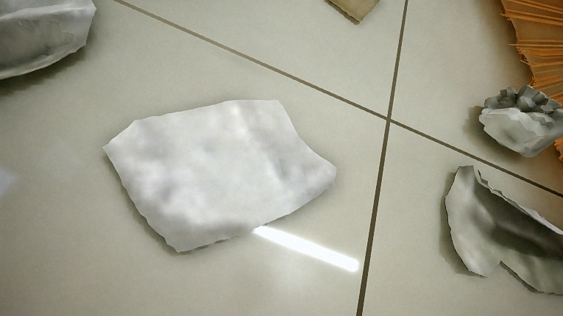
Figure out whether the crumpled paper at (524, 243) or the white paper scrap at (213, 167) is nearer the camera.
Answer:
The white paper scrap
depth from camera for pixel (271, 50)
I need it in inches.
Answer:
7.4 inches
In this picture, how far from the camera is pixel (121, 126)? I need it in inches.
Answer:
5.5 inches
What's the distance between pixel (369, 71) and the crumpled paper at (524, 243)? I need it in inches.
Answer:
6.0 inches
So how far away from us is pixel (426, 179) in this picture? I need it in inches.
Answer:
6.9 inches
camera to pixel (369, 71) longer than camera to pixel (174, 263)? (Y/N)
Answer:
Y
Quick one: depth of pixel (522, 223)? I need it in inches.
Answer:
7.0 inches
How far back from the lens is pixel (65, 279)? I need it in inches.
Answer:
4.3 inches
